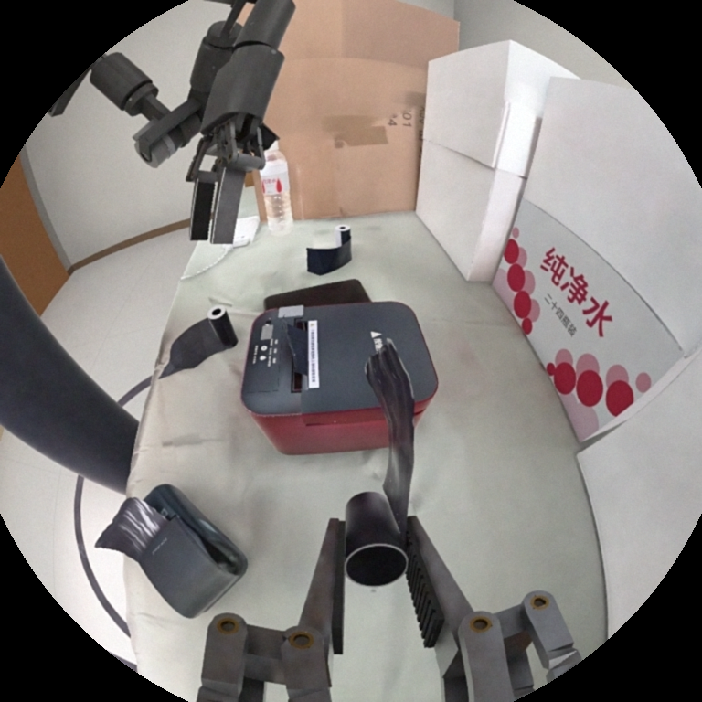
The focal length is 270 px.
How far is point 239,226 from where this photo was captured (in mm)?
602

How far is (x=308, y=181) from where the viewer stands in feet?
1.827

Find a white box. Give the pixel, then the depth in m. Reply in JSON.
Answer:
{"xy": [486, 209], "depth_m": 0.350}

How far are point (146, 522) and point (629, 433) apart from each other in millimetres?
487

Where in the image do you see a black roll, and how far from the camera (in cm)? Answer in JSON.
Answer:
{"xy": [216, 326], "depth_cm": 32.0}

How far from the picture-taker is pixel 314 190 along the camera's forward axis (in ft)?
1.892

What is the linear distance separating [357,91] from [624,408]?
738 millimetres

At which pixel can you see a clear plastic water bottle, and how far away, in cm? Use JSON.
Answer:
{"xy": [276, 161], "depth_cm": 44.7}

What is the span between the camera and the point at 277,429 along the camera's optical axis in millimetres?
206

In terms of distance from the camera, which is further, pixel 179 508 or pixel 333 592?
pixel 179 508

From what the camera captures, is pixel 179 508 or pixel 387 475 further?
pixel 179 508

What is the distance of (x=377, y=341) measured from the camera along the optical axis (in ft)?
0.764

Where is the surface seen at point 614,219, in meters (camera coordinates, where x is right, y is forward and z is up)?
(0.300, 0.168, 0.149)

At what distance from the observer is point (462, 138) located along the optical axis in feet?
1.115

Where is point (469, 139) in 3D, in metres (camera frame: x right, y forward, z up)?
(0.202, 0.322, 0.362)

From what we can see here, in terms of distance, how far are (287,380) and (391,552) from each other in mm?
145

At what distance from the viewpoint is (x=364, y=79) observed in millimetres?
369

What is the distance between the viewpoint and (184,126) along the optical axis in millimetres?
285

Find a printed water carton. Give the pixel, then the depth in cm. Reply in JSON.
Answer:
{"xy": [626, 345], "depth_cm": 18.5}

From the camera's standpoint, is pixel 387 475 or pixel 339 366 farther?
pixel 339 366

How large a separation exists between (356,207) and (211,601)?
0.787m

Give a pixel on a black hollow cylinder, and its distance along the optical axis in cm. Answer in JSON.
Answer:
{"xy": [379, 542], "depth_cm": 8.8}

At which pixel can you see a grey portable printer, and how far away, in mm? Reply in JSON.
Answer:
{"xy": [154, 525], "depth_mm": 154}
